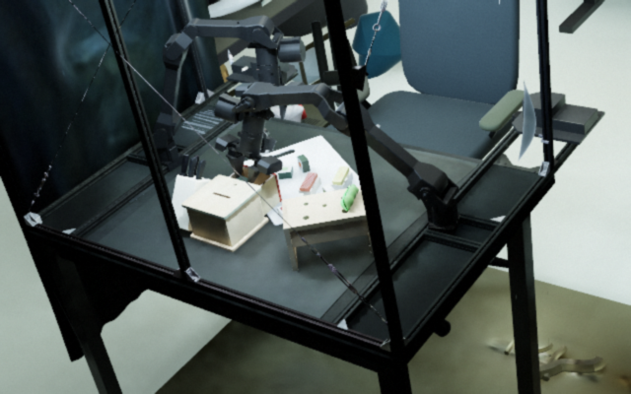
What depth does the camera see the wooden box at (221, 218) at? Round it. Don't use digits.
two hundred forty-five centimetres
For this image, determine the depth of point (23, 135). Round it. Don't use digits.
two hundred sixty-nine centimetres
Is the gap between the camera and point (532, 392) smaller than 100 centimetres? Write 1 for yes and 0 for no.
0
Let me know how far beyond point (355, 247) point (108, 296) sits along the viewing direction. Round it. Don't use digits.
seventy centimetres
